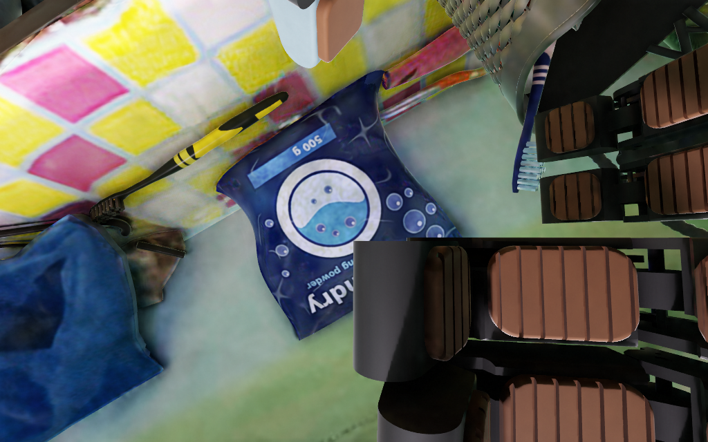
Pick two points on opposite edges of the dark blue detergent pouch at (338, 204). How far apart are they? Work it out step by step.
Real span ~ 15.7 cm
Opposite edges: (256, 252), (405, 166)
Apparent span = sqrt((405 - 256)**2 + (252 - 166)**2) = 172 px
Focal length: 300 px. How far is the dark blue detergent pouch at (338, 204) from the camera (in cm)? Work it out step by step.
Depth = focal length * real span / apparent span = 300 * 15.7 / 172 = 27.4 cm
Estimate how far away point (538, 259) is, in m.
0.059
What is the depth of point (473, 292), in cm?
6.4
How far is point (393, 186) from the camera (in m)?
0.249
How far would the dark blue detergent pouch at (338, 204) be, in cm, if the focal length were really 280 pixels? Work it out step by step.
Depth = focal length * real span / apparent span = 280 * 15.7 / 172 = 25.6 cm
